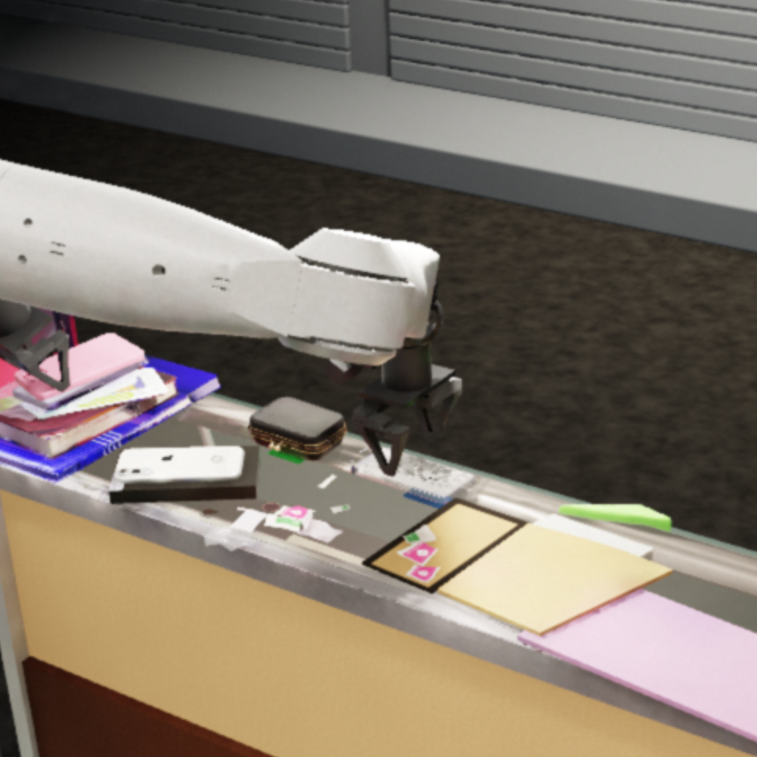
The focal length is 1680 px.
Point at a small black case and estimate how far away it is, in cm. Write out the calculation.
Location: (277, 431)
Endpoints: (252, 413), (341, 442)
Size in pixels = √((341 − 252)² + (442 − 413)²) = 94 px
Actual size ≈ 11.6 cm
Depth = focal length × actual size / size in pixels = 1680 × 11.6 / 94 = 207.3 cm
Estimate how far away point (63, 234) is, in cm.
136.2
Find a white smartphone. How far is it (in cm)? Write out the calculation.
Location: (145, 460)
Endpoints: (116, 466), (243, 463)
Size in pixels = √((243 − 116)² + (466 − 463)²) = 127 px
Actual size ≈ 15.0 cm
Depth = focal length × actual size / size in pixels = 1680 × 15.0 / 127 = 198.4 cm
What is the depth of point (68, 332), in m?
2.209
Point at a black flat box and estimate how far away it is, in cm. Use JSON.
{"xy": [118, 490], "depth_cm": 195.0}
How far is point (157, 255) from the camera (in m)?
1.359
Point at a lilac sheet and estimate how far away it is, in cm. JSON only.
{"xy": [680, 643], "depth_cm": 169.2}
